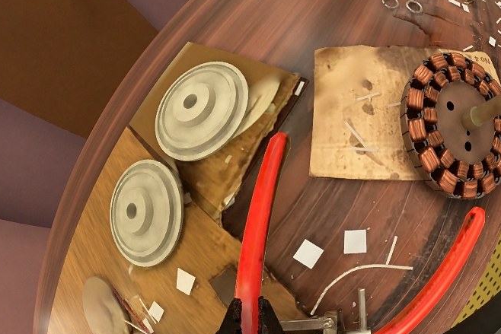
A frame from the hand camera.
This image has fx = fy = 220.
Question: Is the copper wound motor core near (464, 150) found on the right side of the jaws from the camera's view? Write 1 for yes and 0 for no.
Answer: 1

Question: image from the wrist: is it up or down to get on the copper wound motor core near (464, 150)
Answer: Up.

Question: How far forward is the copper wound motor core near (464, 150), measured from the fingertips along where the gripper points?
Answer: 2.0 in.

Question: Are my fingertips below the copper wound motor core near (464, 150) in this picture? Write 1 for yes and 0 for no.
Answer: 1.

